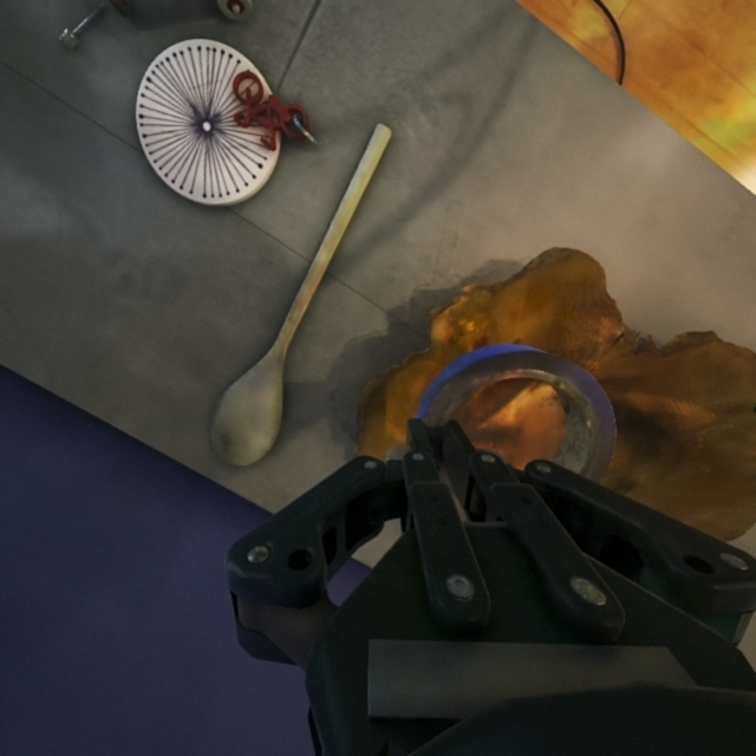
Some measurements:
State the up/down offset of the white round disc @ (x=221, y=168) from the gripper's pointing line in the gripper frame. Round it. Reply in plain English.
In the wrist camera image, the vertical offset of the white round disc @ (x=221, y=168) from the gripper's pointing line is 0.16 m up.
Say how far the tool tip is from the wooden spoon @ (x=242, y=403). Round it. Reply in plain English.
Straight-line range from the fingertips to the wooden spoon @ (x=242, y=403): 0.19 m.
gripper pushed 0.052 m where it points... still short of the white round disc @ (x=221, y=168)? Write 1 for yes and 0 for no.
1
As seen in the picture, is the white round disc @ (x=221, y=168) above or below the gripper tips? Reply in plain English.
The white round disc @ (x=221, y=168) appears above the gripper tips in the picture.
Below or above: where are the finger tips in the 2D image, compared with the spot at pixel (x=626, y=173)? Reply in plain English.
The finger tips appear below the spot at pixel (x=626, y=173) in the 2D image.
